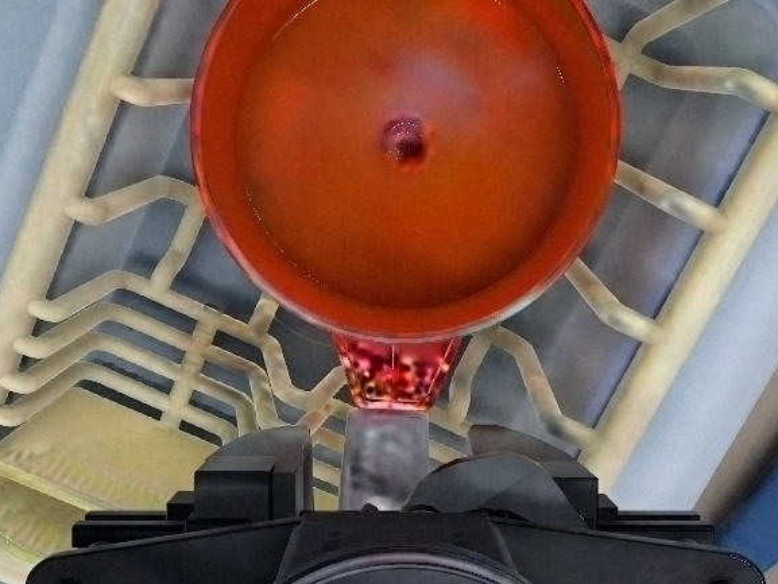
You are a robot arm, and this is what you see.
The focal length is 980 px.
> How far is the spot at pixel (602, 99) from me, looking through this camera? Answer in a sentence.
It's roughly 20.6 cm from the lens.
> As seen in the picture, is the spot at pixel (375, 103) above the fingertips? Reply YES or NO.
YES.
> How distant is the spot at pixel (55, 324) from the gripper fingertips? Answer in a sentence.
Distance is 8.4 cm.
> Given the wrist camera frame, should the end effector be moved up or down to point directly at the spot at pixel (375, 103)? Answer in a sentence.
Camera frame says up.
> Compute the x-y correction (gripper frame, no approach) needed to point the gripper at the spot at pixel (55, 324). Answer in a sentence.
To center the spot at pixel (55, 324) on the tool axis, the gripper moves 7.5 cm to the left and 3.2 cm up.
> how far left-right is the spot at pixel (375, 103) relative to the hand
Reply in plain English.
Roughly 0.3 cm to the left for the spot at pixel (375, 103).
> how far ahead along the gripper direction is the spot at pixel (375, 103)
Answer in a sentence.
That'd be 3.4 cm.
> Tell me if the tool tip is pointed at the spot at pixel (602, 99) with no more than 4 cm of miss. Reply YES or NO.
NO
